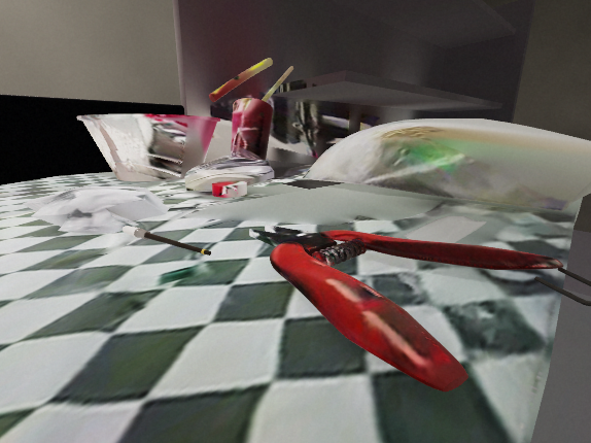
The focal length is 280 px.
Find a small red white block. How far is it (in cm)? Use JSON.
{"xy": [240, 189], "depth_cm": 35.6}
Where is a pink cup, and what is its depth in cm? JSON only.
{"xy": [250, 114], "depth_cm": 54.3}
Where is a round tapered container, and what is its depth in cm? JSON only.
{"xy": [135, 151], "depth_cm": 44.7}
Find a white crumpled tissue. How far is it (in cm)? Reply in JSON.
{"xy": [82, 202], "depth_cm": 24.1}
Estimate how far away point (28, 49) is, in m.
1.188
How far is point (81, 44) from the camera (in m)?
1.294
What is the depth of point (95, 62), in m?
1.337
